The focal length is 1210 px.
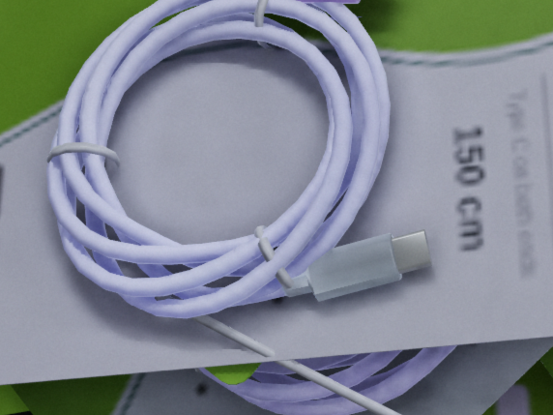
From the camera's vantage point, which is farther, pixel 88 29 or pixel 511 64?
pixel 88 29

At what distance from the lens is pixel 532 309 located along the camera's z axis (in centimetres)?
23.9

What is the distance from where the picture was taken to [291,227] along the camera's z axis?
0.25 meters

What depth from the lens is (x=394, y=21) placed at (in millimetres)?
274

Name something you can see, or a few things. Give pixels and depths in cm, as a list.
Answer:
- packaged charging cable (95, 246): 26.6 cm

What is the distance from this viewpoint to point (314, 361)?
0.869ft

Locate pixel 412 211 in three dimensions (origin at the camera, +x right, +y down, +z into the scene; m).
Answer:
(0.029, 0.001, 0.256)

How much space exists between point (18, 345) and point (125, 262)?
1.18 inches

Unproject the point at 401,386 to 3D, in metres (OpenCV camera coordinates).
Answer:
(0.027, 0.039, 0.260)

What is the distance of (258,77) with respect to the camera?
0.920 feet

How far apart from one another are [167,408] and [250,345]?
0.04 metres

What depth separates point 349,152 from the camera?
254mm

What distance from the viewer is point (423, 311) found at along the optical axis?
0.25m

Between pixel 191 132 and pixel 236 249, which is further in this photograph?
pixel 191 132

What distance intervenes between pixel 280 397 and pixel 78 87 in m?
0.09

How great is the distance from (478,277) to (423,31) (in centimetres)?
6.0

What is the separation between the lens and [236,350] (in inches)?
10.14

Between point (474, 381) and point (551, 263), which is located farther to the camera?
point (474, 381)
